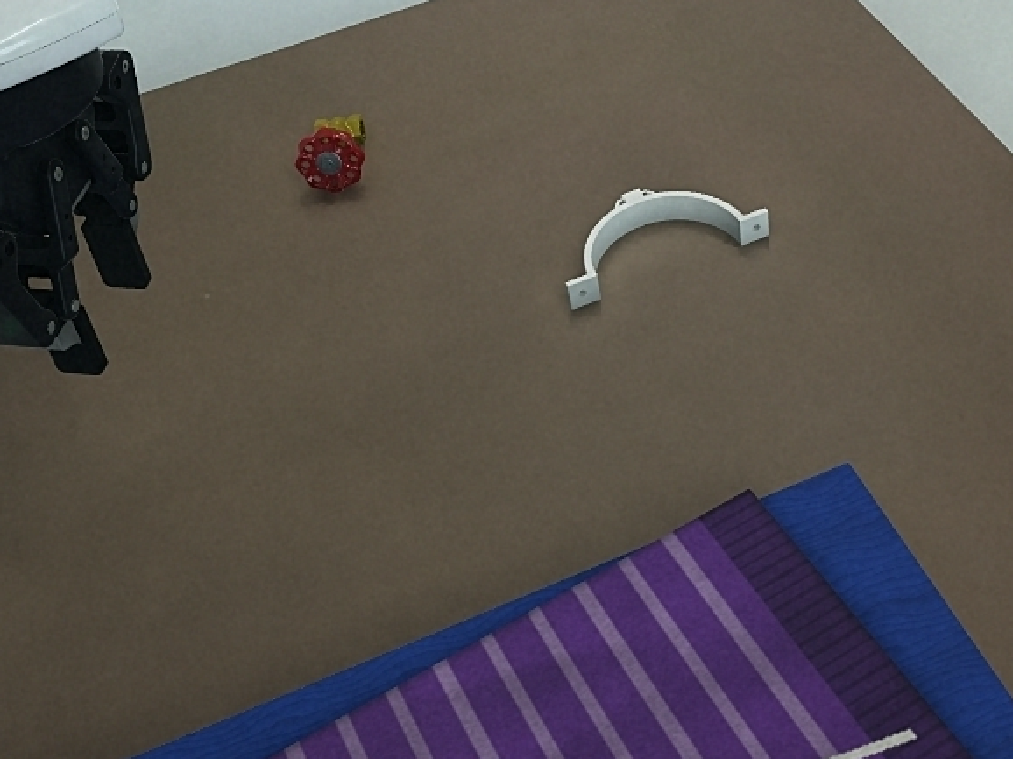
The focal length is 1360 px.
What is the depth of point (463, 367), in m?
0.934
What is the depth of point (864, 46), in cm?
111.7
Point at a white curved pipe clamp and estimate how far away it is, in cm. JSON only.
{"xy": [637, 212], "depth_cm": 99.6}
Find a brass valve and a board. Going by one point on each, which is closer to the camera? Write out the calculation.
Brass valve: pixel (326, 135), depth ≈ 106.2 cm
Board: pixel (966, 689), depth ≈ 61.5 cm
Depths: 61.5 < 106.2
Answer: board
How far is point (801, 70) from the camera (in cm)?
110.7
